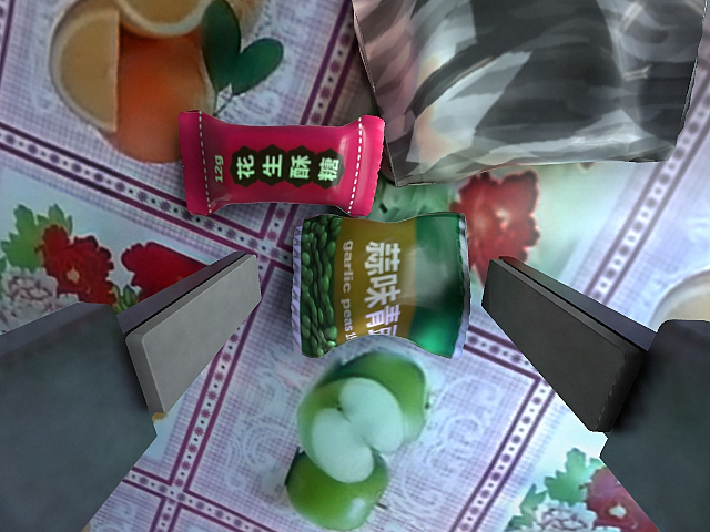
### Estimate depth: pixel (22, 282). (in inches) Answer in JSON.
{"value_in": 4.4}

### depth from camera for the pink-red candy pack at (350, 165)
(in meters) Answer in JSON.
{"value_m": 0.085}

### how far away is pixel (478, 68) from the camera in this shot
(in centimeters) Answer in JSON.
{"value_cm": 7.1}

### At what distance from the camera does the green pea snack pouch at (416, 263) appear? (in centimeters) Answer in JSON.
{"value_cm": 8.4}

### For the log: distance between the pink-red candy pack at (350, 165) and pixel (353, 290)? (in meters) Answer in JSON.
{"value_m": 0.041}

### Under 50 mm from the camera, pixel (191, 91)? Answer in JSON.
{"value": false}

